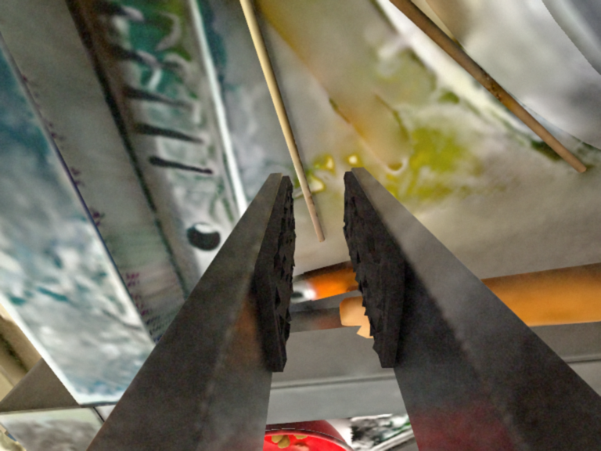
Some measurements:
Out of the long chopstick at (422, 22) and point (574, 134), the one further from the camera is point (574, 134).
Looking through the camera, point (272, 268) is about 1.7 inches away.
The distance between the camera and point (491, 81) comes out to 6.1 inches.
In this image, the depth of point (361, 311) is roughly 7.1 inches.
From the viewpoint of this photo, point (569, 270) is 6.1 inches away.
